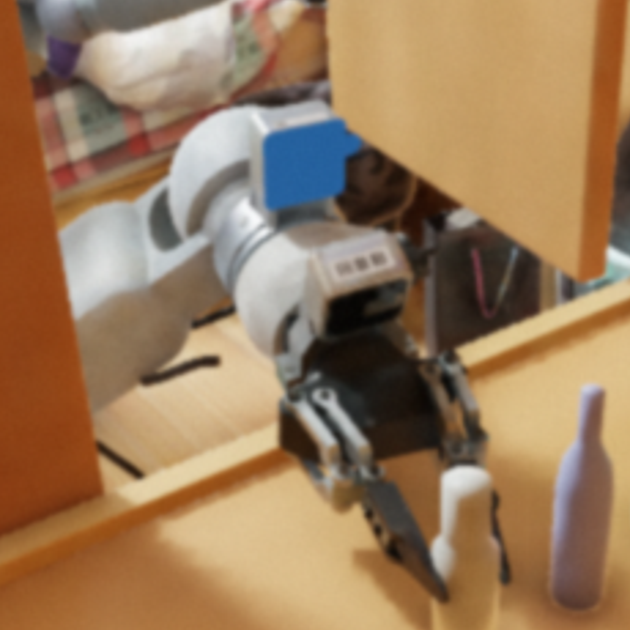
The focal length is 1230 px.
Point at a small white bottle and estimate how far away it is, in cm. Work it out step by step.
Pixel: (461, 573)
Opposite edges: (432, 558), (501, 558)
Span in pixels = 501 - 432 = 69 px
True span ≈ 2.7 cm
Depth = focal length · true span / span in pixels = 1230 · 2.7 / 69 = 48.1 cm
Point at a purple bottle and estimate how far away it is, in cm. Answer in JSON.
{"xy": [573, 483], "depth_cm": 50.4}
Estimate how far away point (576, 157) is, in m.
0.75
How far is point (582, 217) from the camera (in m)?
0.76
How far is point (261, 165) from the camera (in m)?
0.60
